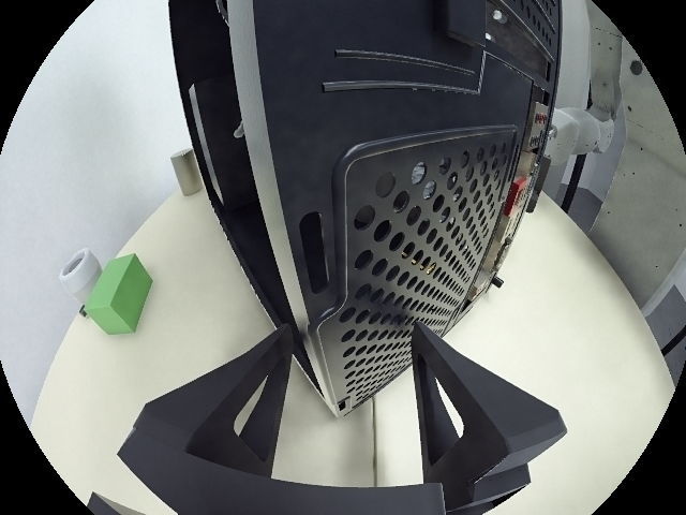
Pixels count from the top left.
**Question:** Distance of the green box at column 122, row 278 relative to the spot at pixel column 495, row 246, in inches? Just the number.
**Answer:** 13.7

**Question:** For this image, is the green box at column 122, row 278 less than 15 in away from the camera?
**Answer:** Yep.

**Question:** Let me know the depth of the spot at pixel column 511, row 267. [inches] Just the number.
**Answer:** 9.4

**Question:** What is the depth value of the spot at pixel column 283, row 426, in inches? Just the number.
**Answer:** 5.4

**Question:** How far does the camera sit from the spot at pixel column 229, row 85, in inches? Just the number.
**Answer:** 8.7

**Question:** What's the depth of the spot at pixel column 605, row 337 in this frame, in inches? Just the number.
**Answer:** 5.9

